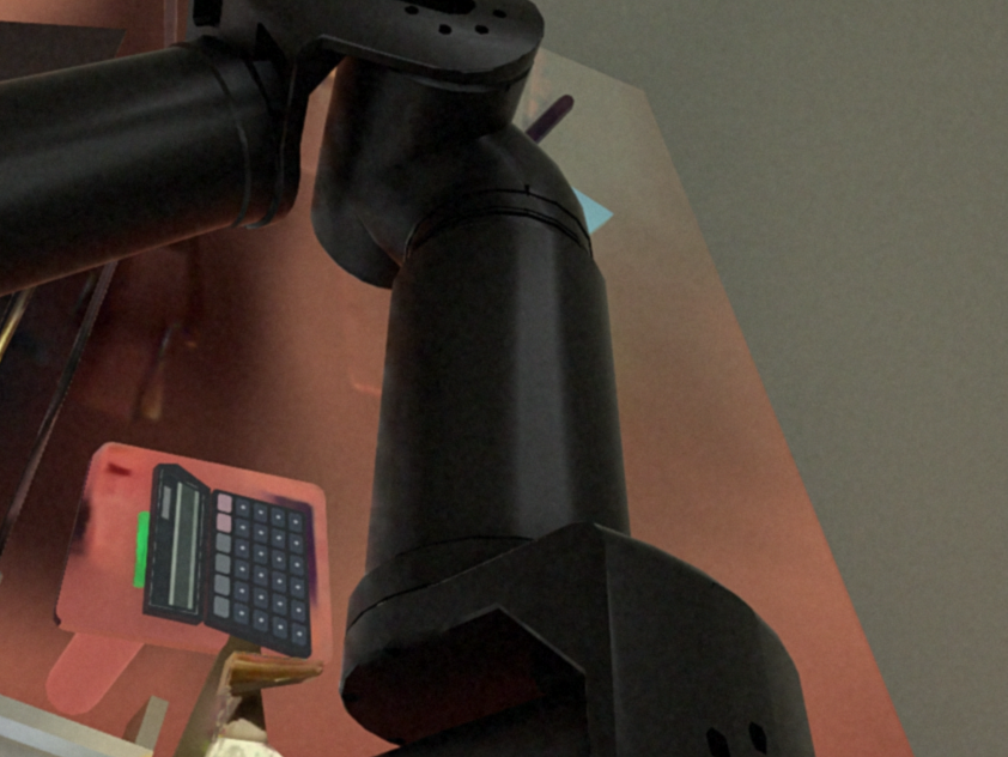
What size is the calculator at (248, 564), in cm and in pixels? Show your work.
Actual size ≈ 21.2 cm
Opposite edges: (148, 535), (308, 582)
Size in pixels = √((308 - 148)² + (582 - 535)²) = 167 px
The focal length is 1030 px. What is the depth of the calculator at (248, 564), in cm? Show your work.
Distance from the camera = focal length · actual size / size in pixels = 1030 · 21.2 / 167 = 130.8 cm
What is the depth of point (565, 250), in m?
0.374
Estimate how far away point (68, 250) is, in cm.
37.9
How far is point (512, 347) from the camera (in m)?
0.334
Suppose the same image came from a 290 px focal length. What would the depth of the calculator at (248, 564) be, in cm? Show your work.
Distance from the camera = focal length · actual size / size in pixels = 290 · 21.2 / 167 = 36.8 cm
